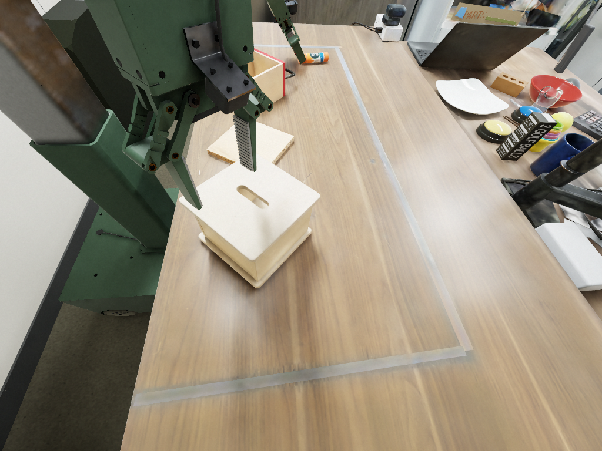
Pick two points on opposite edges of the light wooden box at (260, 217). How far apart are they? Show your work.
Actual size ≈ 18.4 cm
Endpoints: (214, 176), (296, 249)
Apparent size = √((296 − 214)² + (249 − 176)²) = 110 px
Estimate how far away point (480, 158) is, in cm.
60.0
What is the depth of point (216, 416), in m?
0.30
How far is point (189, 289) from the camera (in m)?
0.38
